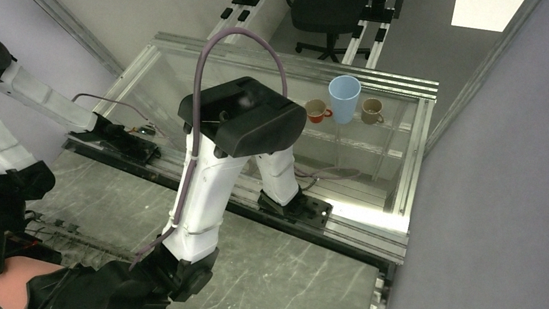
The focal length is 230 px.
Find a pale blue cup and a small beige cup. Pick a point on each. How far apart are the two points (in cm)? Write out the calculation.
Pale blue cup: at (348, 93), depth: about 71.4 cm
Small beige cup: at (371, 113), depth: about 68.9 cm
Gap across the image: about 9.2 cm
Depth gap = 71.4 - 68.9 = 2.5 cm
Straight-line distance = sqrt(gap across the image^2 + depth gap^2) = sqrt(9.2^2 + 2.5^2) = 9.5 cm
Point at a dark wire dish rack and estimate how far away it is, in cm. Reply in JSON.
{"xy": [125, 252], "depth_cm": 54.9}
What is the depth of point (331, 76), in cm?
85.6
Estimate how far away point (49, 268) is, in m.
0.377
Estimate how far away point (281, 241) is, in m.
0.625
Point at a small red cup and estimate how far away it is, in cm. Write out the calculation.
Pixel: (318, 108)
Edge pixels: (311, 99), (322, 119)
Apparent size = sqrt((322 - 311)^2 + (119 - 99)^2) = 23 px
Actual size: about 7.3 cm
Depth = focal length * actual size / apparent size = 230 * 7.3 / 23 = 73.0 cm
